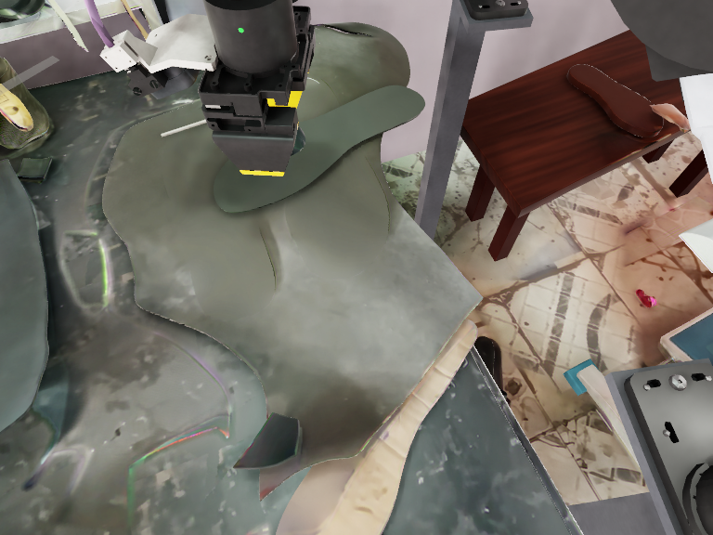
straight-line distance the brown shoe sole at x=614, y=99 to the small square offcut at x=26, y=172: 99.7 cm
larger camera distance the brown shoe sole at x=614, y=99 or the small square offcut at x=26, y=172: the brown shoe sole
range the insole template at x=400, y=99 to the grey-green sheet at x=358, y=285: 23.1 cm
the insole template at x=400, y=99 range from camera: 54.0 cm
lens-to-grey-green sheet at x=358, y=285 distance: 43.3 cm
